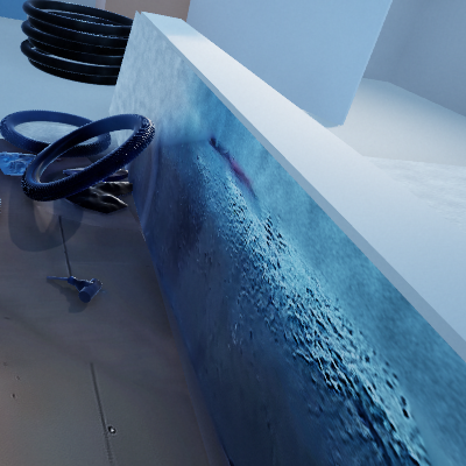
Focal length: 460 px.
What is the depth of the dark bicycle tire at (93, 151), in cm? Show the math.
Real span ≈ 41.2 cm
Opposite edges: (23, 190), (151, 120)
Apparent span = √((151 − 23)² + (190 − 120)²) = 146 px
Distance = focal length × real span / apparent span = 460 × 41.2 / 146 = 129.8 cm
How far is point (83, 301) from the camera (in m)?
0.998
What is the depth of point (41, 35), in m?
2.360
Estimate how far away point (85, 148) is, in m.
1.623
